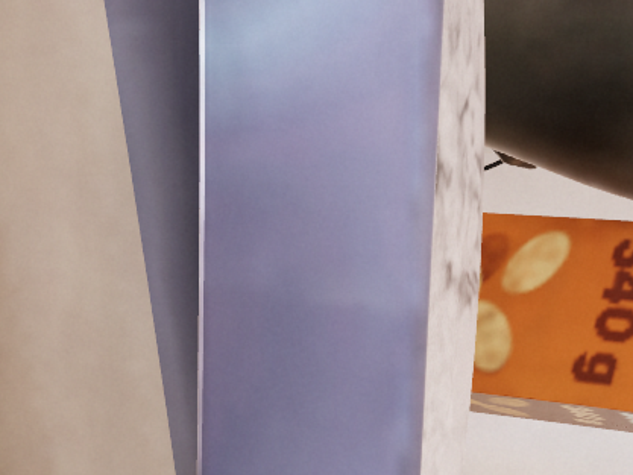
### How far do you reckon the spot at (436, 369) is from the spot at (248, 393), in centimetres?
Roughly 42.2 cm in a straight line.

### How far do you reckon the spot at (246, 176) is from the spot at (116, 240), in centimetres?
Roughly 4.4 cm in a straight line.

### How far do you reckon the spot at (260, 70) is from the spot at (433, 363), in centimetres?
Roughly 43.1 cm in a straight line.

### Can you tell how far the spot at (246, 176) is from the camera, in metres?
Roughly 0.152 m.

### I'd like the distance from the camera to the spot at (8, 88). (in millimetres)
Roughly 187 mm from the viewpoint.

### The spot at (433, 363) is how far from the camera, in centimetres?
Estimated at 56.9 cm.

